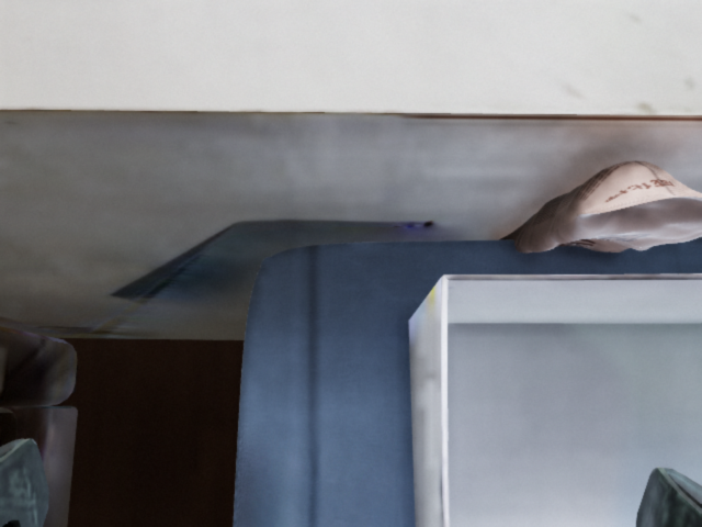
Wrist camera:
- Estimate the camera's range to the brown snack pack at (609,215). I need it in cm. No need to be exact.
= 22
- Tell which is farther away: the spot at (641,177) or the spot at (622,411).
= spot at (622,411)
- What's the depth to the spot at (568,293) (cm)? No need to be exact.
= 24
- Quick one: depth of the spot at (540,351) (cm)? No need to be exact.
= 32
